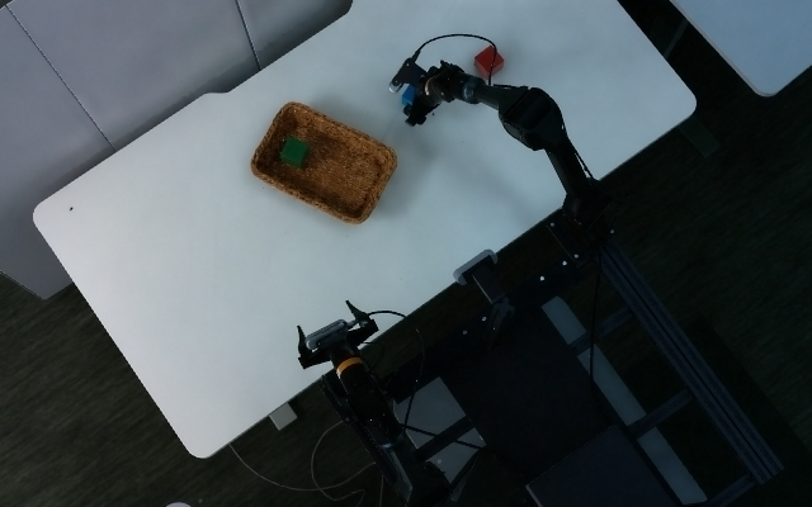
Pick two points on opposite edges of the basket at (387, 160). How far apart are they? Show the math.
Physical size ≈ 30.0 cm
Edges: (265, 133), (383, 192)
Size in pixels = √((383 - 265)² + (192 - 133)²) = 132 px
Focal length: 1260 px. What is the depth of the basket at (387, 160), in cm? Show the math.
Depth = focal length · physical size / size in pixels = 1260 · 30.0 / 132 = 286.4 cm
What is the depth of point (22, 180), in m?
2.782
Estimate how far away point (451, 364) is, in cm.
272.6
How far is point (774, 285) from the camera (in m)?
3.584
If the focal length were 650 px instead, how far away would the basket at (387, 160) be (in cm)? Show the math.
Depth = focal length · physical size / size in pixels = 650 · 30.0 / 132 = 147.7 cm
